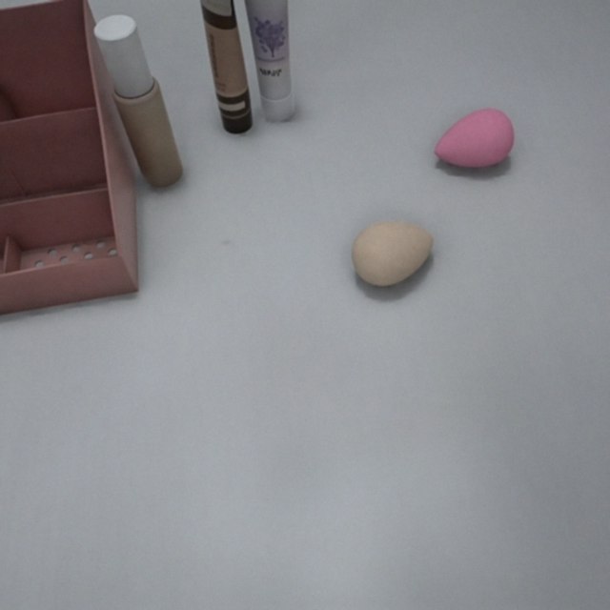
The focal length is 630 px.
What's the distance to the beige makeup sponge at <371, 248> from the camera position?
About 0.376 metres.
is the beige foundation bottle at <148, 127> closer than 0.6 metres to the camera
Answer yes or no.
yes
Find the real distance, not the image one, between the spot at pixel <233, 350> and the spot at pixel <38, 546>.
I get 0.147 metres.
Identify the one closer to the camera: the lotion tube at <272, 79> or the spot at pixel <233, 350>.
Should be the spot at pixel <233, 350>.
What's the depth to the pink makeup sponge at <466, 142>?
Its depth is about 0.432 metres.
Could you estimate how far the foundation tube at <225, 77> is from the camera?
0.448 metres, roughly.
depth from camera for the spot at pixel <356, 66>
That's 0.529 metres.
